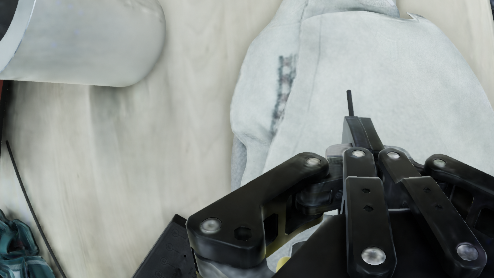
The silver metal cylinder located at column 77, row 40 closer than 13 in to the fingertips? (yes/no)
yes
